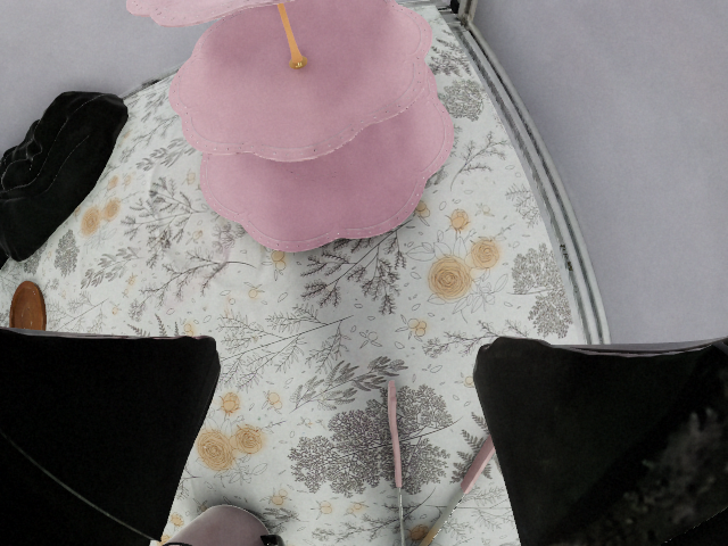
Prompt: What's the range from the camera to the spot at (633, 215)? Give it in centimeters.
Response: 24.9

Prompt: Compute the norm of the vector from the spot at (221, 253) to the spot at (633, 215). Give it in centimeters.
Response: 40.2

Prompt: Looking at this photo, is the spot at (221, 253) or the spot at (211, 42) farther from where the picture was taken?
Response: spot at (221, 253)

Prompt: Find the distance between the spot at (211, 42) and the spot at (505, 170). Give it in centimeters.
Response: 30.0

